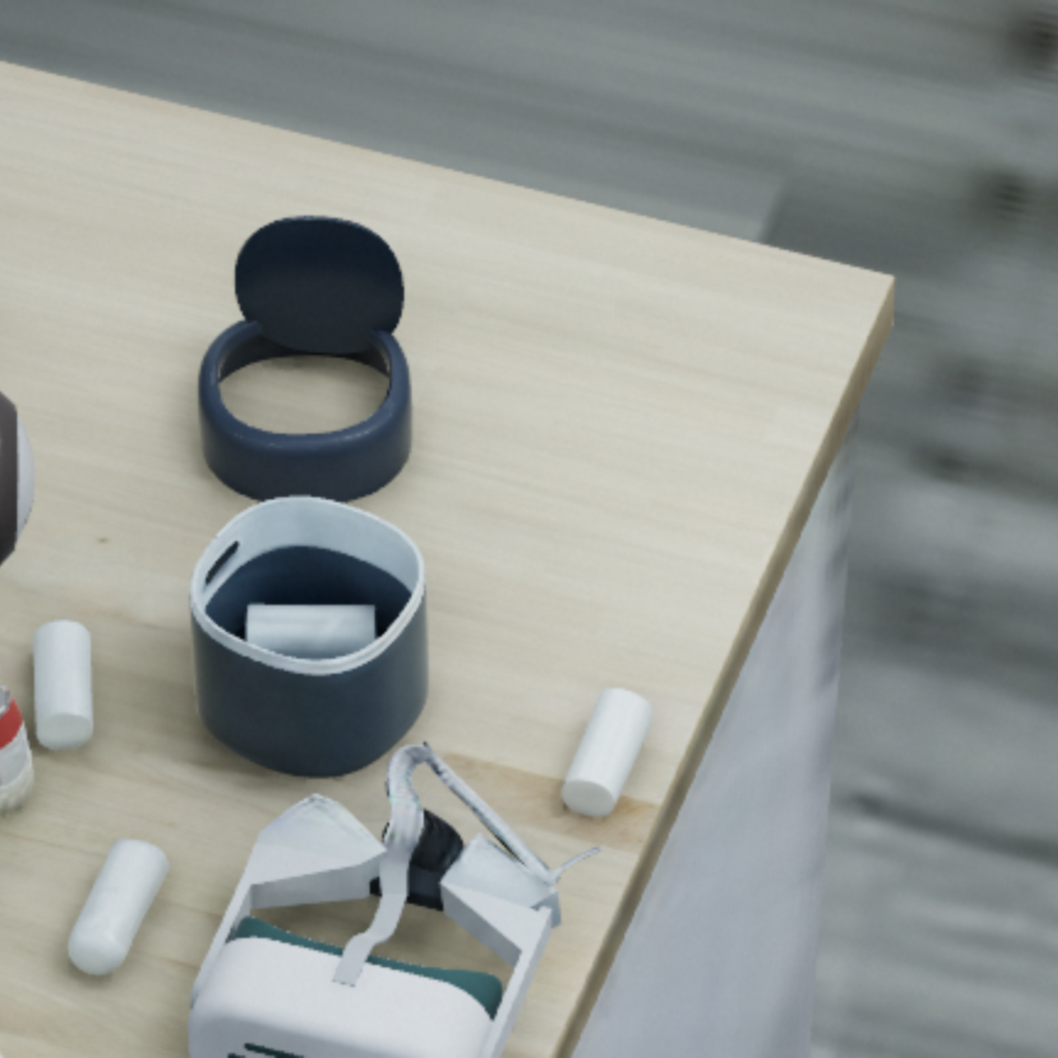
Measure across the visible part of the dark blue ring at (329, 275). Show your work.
Real size ~ 12.7 cm
Edge pixels: (203, 358), (405, 358)
Apparent size = 405 - 203 = 202 px
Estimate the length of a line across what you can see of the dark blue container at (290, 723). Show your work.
Real size ~ 17.2 cm
Edge pixels: (308, 497), (308, 778)
Apparent size = 778 - 497 = 281 px
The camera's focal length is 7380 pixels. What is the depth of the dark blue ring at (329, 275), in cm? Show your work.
Distance from the camera = focal length * real size / apparent size = 7380 * 12.7 / 202 = 464.0 cm
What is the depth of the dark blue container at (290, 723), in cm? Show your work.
Distance from the camera = focal length * real size / apparent size = 7380 * 17.2 / 281 = 451.7 cm
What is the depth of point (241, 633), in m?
4.536
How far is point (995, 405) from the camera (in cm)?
590.4
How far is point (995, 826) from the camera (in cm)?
558.6
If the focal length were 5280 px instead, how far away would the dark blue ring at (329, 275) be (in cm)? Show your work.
Distance from the camera = focal length * real size / apparent size = 5280 * 12.7 / 202 = 332.0 cm
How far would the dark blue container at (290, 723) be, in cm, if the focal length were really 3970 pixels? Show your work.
Distance from the camera = focal length * real size / apparent size = 3970 * 17.2 / 281 = 243.0 cm
